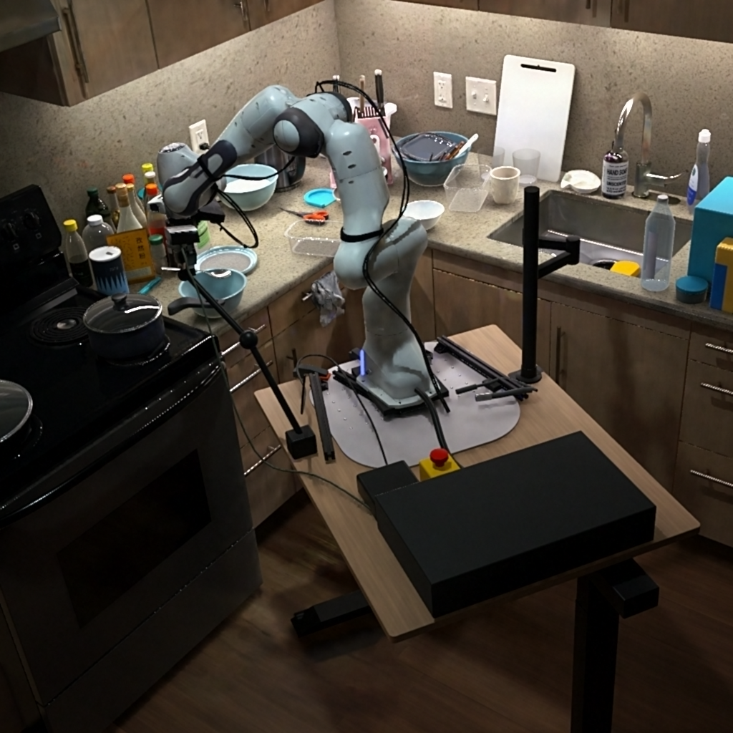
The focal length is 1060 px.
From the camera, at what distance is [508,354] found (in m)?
2.700

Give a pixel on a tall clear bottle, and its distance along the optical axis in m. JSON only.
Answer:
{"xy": [652, 252], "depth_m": 2.746}

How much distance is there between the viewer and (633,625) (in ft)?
9.766

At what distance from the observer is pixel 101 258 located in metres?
2.901

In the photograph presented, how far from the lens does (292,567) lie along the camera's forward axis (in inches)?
128.54

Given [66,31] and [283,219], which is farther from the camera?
[283,219]

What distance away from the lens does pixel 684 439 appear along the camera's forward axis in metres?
2.968

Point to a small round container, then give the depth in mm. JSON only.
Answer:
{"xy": [698, 289], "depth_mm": 2723}

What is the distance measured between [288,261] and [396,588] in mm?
1325

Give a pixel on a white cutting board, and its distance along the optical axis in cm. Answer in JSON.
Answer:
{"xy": [547, 102], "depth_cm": 335.9}

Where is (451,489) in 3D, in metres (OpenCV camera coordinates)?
(0.171, 0.248, 2.133)

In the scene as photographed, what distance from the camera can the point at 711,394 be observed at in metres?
2.840

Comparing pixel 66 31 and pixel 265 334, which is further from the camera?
pixel 265 334

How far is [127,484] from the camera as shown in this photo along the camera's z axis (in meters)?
2.552

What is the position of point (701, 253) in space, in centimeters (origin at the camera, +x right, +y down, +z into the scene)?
(86.9, -29.4, 273.9)

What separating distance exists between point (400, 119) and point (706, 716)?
2.227 metres

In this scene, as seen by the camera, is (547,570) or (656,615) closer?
(547,570)

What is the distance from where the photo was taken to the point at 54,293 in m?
2.914

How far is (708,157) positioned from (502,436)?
1.302 meters

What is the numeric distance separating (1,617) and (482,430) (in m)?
1.180
